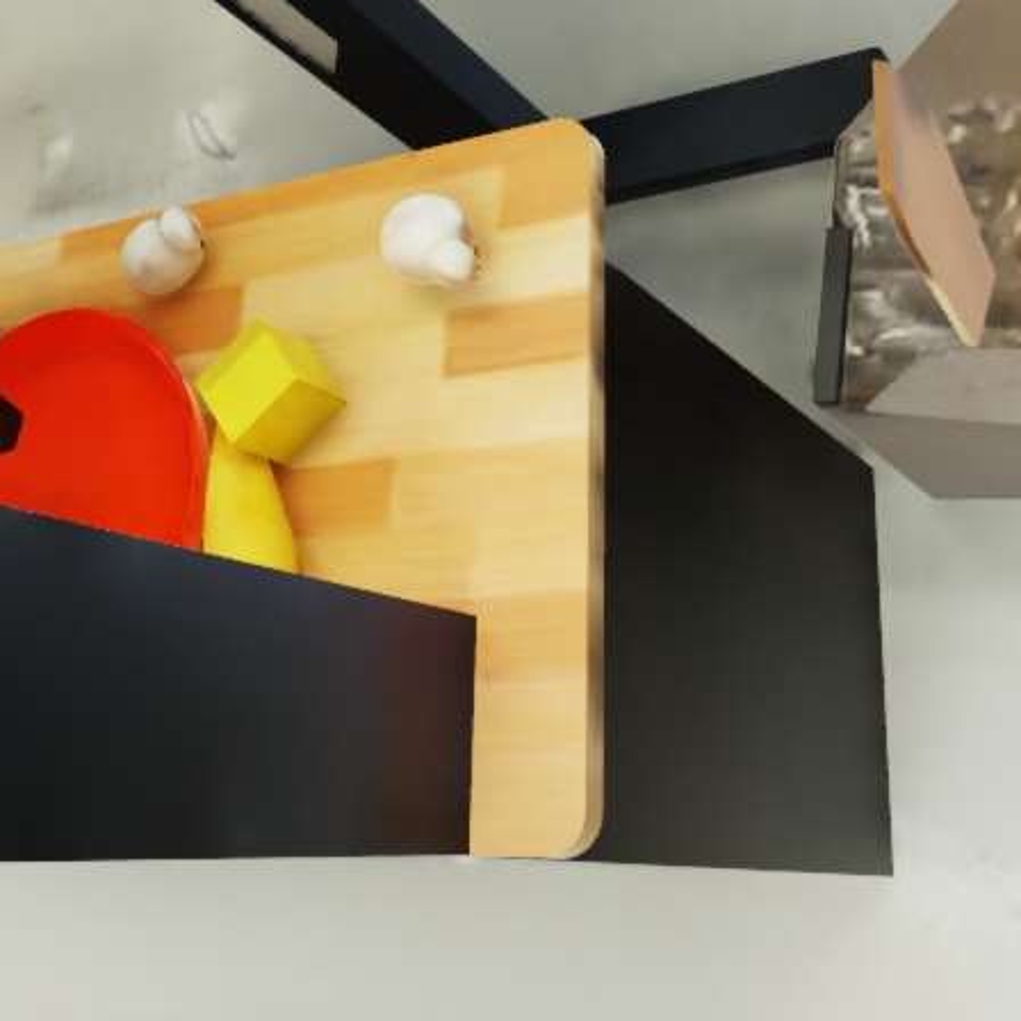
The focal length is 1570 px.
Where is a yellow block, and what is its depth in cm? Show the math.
Location: (256, 372)
Edges: (225, 350), (313, 437)
Apparent size = √((313 − 225)² + (437 − 350)²) = 124 px
Physical size ≈ 5.1 cm
Depth = focal length × physical size / apparent size = 1570 × 5.1 / 124 = 64.6 cm
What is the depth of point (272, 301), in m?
0.693
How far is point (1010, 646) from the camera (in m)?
1.023
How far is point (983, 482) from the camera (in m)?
1.010
